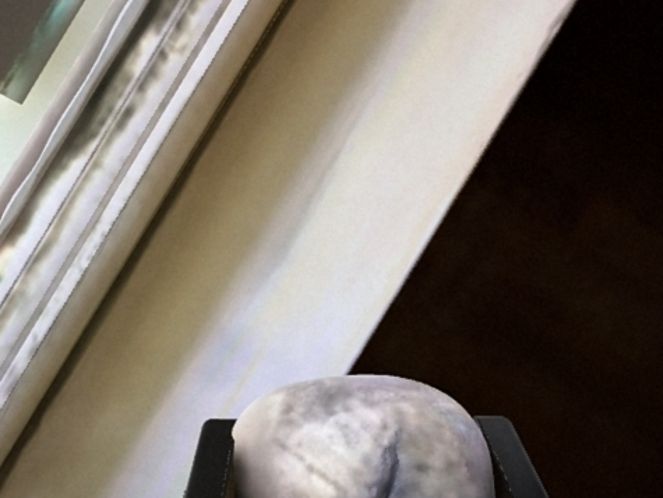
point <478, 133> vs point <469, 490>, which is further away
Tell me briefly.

Depth comparison of point <478, 133> and point <469, 490>: the farther is point <478, 133>.

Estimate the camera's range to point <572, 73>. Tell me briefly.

The depth of point <572, 73> is 37.8 inches.

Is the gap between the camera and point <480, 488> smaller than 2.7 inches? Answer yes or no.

no

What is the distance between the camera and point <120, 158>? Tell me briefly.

The camera sees point <120, 158> at a depth of 8.5 inches.

